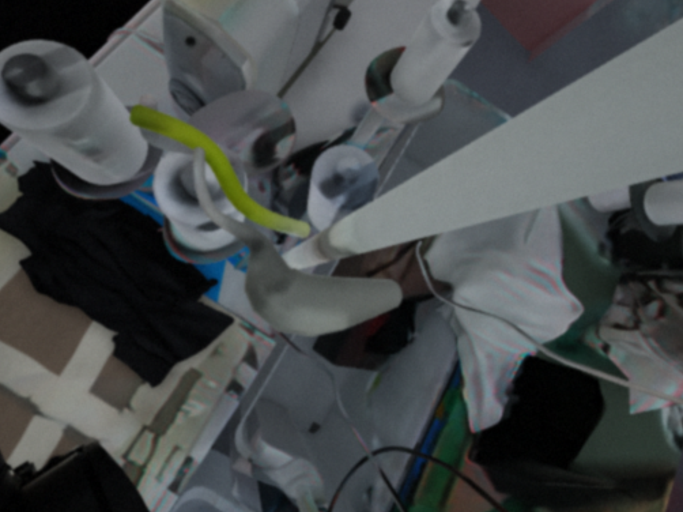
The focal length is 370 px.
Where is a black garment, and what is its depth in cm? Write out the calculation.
Location: (144, 307)
Endpoints: (17, 188), (204, 348)
Size in the image = √((204 − 17)² + (348 − 188)²) = 246 px
True size ≈ 35.5 cm
Depth = focal length × true size ÷ size in the image = 370 × 35.5 ÷ 246 = 53.4 cm
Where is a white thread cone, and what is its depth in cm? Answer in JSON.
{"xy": [59, 96], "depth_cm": 28.5}
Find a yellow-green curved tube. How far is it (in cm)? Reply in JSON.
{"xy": [143, 115], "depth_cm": 17.5}
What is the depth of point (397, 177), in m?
1.149
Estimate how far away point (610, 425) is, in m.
0.743
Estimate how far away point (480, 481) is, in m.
0.654
